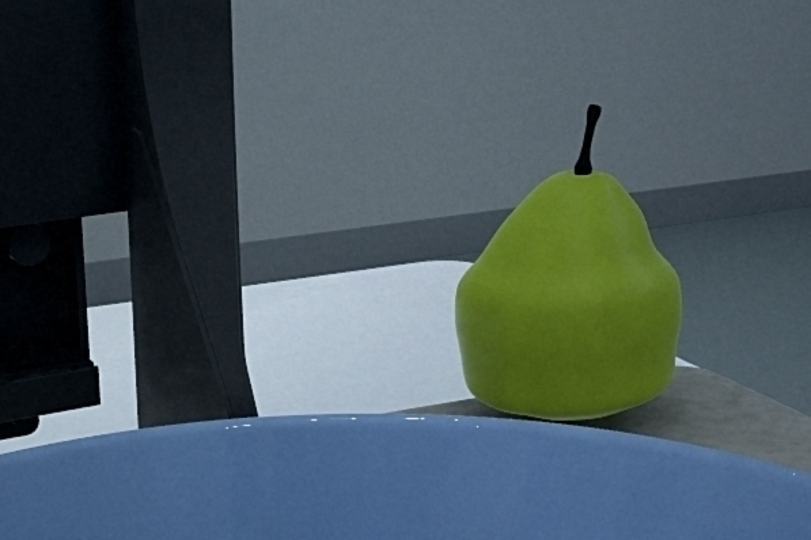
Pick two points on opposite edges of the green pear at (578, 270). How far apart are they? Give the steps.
Real size ≈ 6.3 cm
Opposite edges: (455, 327), (650, 238)
Size in the image = √((650 − 455)² + (327 − 238)²) = 214 px
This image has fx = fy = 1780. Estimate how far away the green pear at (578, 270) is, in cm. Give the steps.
Depth = focal length × real size / size in the image = 1780 × 6.3 / 214 = 52.4 cm
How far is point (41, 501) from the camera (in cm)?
29.5
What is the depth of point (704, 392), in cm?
57.1
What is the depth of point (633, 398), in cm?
52.6
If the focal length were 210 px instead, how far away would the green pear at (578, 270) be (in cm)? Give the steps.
Depth = focal length × real size / size in the image = 210 × 6.3 / 214 = 6.2 cm
